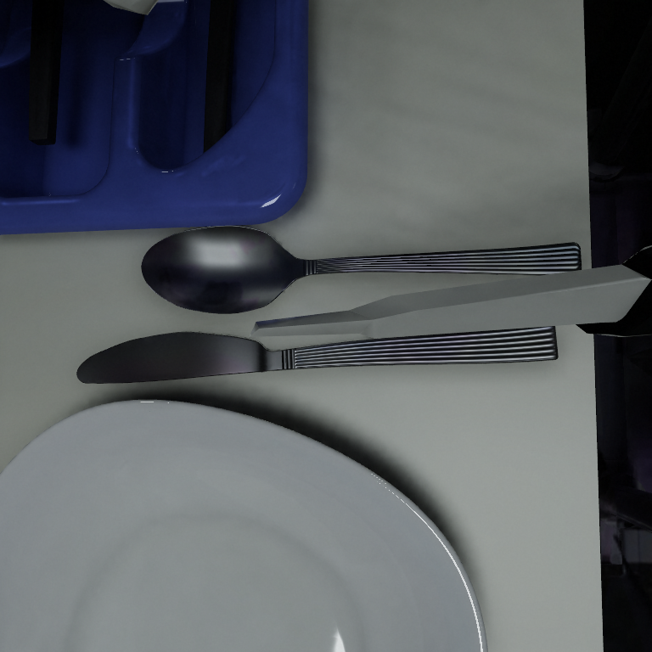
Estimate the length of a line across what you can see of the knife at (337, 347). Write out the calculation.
Actual size ≈ 20.4 cm
Edges: (84, 361), (555, 336)
Apparent size = sqrt((555 - 84)^2 + (361 - 336)^2) = 472 px
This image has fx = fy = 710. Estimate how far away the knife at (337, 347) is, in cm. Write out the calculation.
Distance = focal length * actual size / apparent size = 710 * 20.4 / 472 = 30.7 cm
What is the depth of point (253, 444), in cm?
26.6
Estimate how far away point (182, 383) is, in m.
0.312
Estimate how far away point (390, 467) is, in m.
0.293
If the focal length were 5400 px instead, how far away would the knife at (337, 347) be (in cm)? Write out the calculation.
Distance = focal length * actual size / apparent size = 5400 * 20.4 / 472 = 233.4 cm
